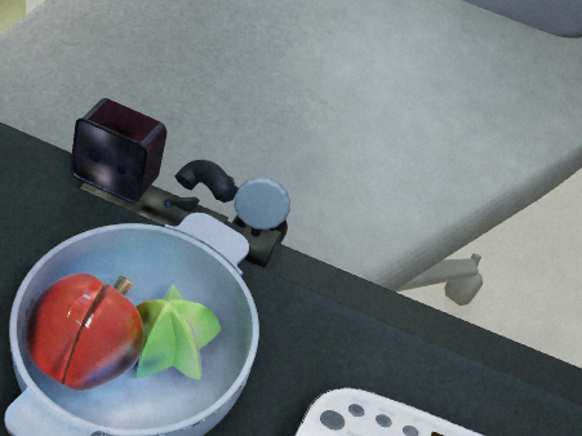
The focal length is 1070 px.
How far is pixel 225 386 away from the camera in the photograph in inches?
21.79

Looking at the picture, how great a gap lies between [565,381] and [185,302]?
0.752ft

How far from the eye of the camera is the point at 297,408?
57.2 centimetres

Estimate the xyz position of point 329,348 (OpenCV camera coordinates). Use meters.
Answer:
(0.022, 0.073, 0.598)

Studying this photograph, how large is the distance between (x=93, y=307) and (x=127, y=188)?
12.4 centimetres

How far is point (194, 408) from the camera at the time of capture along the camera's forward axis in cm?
55.3

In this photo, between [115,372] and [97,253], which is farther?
[97,253]

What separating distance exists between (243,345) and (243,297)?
0.083ft

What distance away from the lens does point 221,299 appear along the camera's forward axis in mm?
573

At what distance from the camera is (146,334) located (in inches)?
21.75

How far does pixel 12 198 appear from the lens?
62.5 centimetres

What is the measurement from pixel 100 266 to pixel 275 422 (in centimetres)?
12.4

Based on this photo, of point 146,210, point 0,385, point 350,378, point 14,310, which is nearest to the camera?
point 14,310

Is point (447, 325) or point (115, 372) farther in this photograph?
point (447, 325)

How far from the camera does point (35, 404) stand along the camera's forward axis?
1.611 ft

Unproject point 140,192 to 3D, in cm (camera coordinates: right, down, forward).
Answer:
(-8.6, -1.4, 61.8)

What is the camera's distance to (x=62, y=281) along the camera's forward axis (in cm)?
52.5

